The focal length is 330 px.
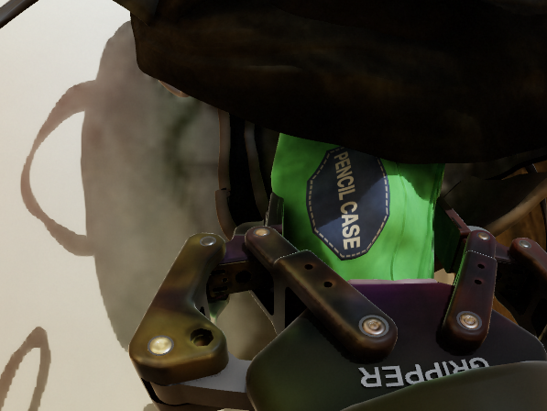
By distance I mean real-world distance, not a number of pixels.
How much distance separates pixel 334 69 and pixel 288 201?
0.202 feet

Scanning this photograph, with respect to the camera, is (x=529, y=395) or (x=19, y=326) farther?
(x=19, y=326)

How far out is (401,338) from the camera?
7.4cm

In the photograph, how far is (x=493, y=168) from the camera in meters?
0.22

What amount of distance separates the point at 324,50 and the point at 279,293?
0.274 ft

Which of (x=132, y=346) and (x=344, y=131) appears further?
(x=344, y=131)

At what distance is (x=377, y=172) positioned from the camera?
127 mm

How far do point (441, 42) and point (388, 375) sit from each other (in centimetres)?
13.1

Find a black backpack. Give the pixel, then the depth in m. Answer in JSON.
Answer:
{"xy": [464, 53], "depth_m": 0.121}

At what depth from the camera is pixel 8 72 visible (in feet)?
0.57

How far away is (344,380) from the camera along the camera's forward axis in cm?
6.4

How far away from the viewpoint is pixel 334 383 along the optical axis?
6.4 centimetres

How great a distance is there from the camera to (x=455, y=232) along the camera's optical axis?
12.5 centimetres

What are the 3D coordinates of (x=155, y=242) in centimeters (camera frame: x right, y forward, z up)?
(-7.4, 19.9, -2.3)

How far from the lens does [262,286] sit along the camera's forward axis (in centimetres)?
12.1

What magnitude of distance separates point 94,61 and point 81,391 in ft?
0.74

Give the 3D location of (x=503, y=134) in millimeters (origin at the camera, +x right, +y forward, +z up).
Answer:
(111, 132, 35)

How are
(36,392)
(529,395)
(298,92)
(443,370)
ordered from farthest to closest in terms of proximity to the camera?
1. (36,392)
2. (298,92)
3. (443,370)
4. (529,395)
